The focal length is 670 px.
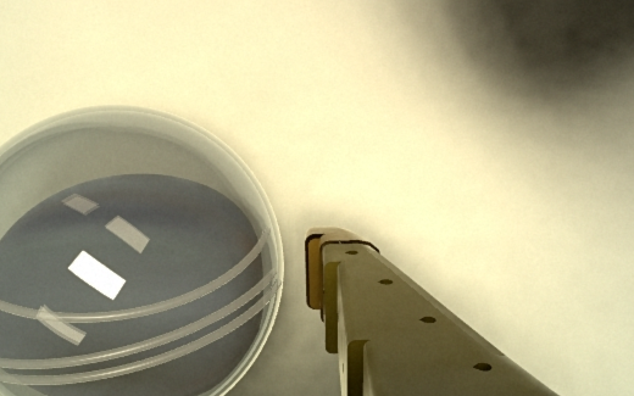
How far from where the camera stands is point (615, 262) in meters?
0.12

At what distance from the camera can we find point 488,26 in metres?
0.12

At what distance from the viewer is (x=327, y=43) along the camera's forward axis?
124mm

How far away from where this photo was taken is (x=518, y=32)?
122 mm

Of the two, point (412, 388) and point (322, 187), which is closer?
point (412, 388)

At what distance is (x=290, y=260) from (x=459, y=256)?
0.03m

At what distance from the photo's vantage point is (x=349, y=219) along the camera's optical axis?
126 millimetres

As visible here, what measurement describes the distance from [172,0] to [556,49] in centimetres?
7.1

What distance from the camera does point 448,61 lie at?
123 mm

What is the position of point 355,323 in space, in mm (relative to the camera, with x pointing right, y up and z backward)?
(4, -13, -72)

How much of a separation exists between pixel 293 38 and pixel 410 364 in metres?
0.08

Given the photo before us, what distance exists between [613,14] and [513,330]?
0.06 metres

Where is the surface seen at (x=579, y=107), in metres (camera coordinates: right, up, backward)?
(0.047, 0.016, -0.123)

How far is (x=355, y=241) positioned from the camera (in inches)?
4.05

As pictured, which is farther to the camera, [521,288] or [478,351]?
[521,288]

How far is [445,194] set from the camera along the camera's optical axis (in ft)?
0.41
